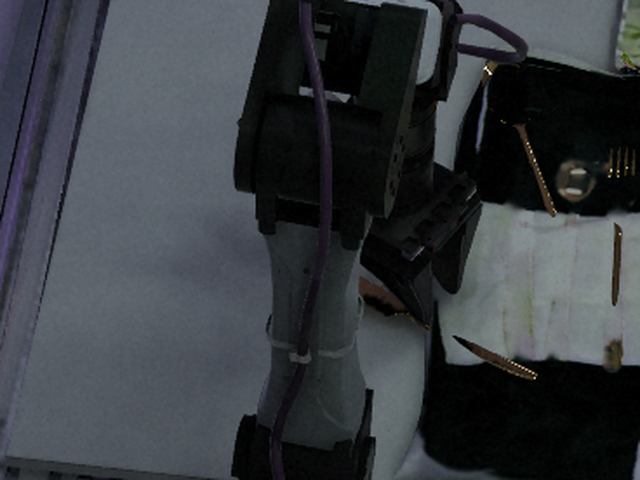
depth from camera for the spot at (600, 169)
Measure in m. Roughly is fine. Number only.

2.3

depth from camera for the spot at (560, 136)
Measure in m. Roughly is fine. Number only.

2.3

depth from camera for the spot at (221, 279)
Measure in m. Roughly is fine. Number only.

2.2

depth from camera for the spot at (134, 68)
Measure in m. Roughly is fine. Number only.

2.3

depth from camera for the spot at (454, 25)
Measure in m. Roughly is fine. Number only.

2.0

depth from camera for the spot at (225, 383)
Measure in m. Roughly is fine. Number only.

2.1

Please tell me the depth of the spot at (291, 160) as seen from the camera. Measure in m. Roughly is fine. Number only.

1.7

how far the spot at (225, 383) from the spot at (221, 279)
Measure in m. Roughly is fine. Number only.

0.1

